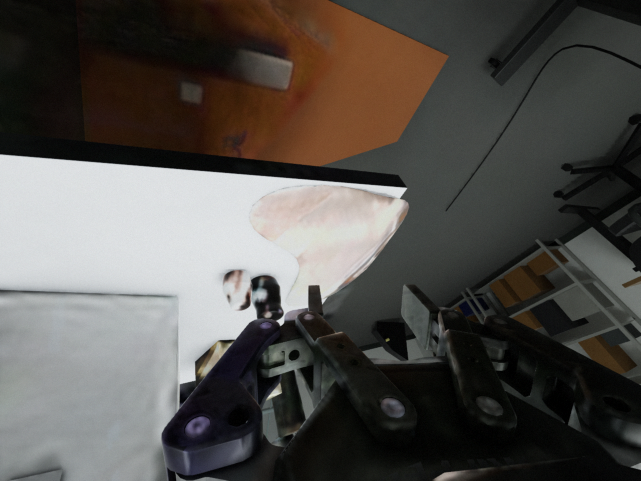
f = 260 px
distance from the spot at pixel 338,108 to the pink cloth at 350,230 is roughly 27.7 inches
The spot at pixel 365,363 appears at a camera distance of 3.3 inches.
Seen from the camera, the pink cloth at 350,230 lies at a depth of 16.3 inches.
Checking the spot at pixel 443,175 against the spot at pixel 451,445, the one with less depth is the spot at pixel 451,445.
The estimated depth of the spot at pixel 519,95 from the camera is 45.9 inches.
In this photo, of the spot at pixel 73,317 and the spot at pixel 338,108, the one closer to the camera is the spot at pixel 73,317.
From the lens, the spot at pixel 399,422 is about 2.5 inches away.
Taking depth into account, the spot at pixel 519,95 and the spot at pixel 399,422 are 61.2 inches apart.
